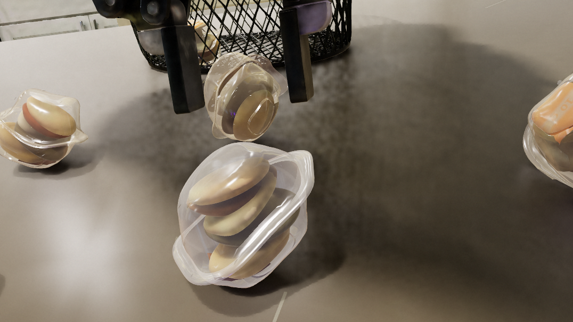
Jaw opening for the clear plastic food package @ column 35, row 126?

40 millimeters.

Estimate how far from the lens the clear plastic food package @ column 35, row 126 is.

209 millimeters.

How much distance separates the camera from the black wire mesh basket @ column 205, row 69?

344 millimeters.

